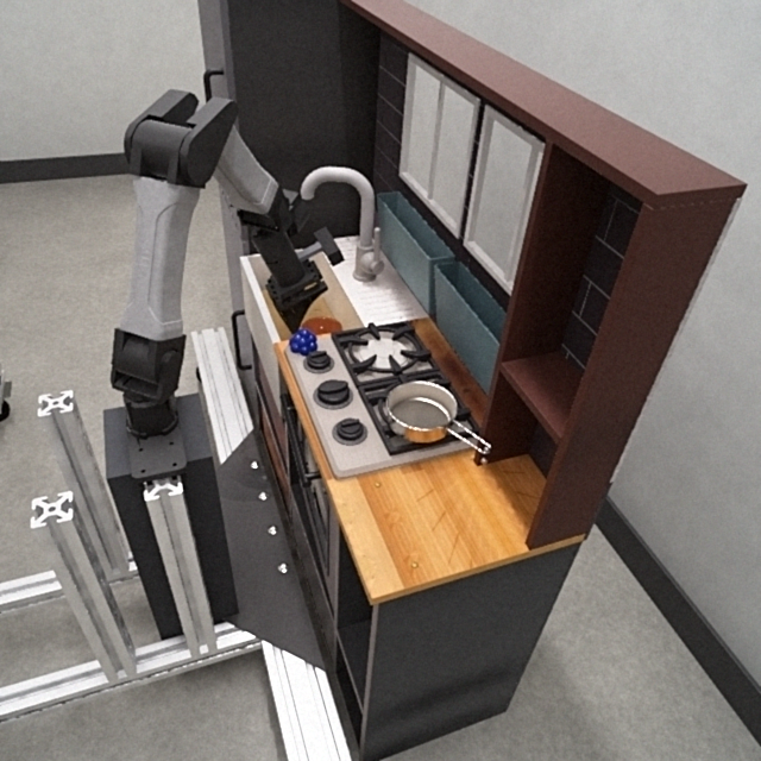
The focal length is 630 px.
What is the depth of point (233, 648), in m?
1.139
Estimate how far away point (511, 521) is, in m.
0.825
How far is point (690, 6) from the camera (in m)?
1.036
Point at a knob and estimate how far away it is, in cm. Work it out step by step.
Pixel: (348, 433)
Endpoints: (332, 431), (367, 431)
Size in the image = 367 - 332 = 35 px
Actual size ≈ 5.2 cm
Distance = focal length × actual size / size in the image = 630 × 5.2 / 35 = 93.6 cm
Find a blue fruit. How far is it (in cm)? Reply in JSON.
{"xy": [307, 344], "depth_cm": 103.9}
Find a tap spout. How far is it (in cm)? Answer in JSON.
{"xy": [369, 208], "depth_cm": 116.8}
